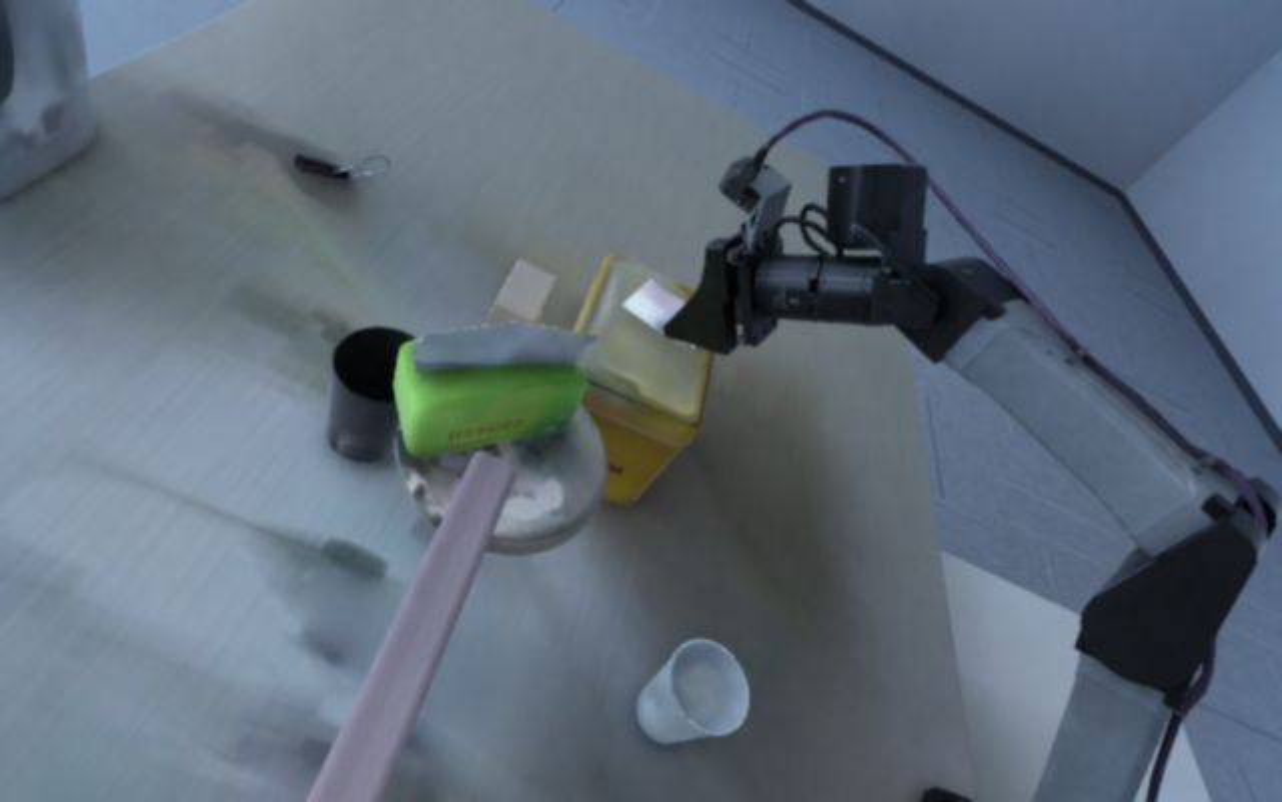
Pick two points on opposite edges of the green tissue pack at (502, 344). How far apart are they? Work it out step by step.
Physical span ≈ 13.2 cm
Edges: (412, 349), (596, 340)
Apparent span = sqrt((596 - 412)^2 + (349 - 340)^2) = 184 px
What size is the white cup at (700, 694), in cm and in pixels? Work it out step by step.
Physical span ≈ 10.4 cm
Edges: (655, 741), (736, 659)
Apparent span = sqrt((736 - 655)^2 + (741 - 659)^2) = 115 px
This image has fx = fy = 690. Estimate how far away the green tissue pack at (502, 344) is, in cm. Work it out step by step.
Distance = focal length * physical span / apparent span = 690 * 13.2 / 184 = 49.5 cm
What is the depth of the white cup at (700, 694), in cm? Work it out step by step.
Distance = focal length * physical span / apparent span = 690 * 10.4 / 115 = 62.4 cm
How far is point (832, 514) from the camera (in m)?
0.892
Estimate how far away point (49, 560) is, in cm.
51.1
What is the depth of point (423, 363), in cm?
48.1
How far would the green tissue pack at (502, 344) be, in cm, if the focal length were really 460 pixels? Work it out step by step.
Distance = focal length * physical span / apparent span = 460 * 13.2 / 184 = 33.0 cm
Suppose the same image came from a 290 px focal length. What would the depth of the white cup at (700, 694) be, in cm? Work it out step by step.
Distance = focal length * physical span / apparent span = 290 * 10.4 / 115 = 26.2 cm
